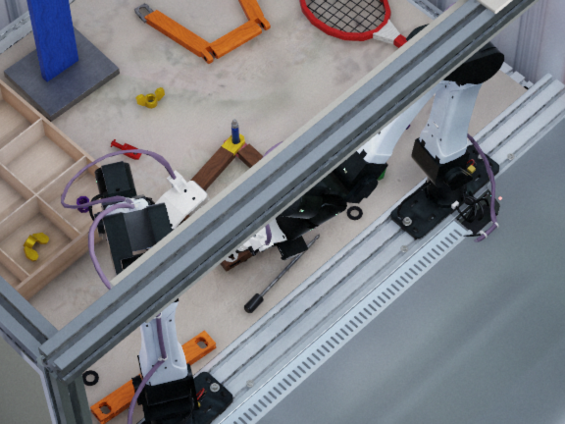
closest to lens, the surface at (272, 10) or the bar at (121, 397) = The bar at (121, 397)
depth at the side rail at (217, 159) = 3.13 m
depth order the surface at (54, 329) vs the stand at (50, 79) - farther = The stand at (50, 79)
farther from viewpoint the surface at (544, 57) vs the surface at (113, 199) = The surface at (544, 57)
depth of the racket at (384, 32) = 3.28 m
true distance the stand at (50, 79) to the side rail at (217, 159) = 0.34 m
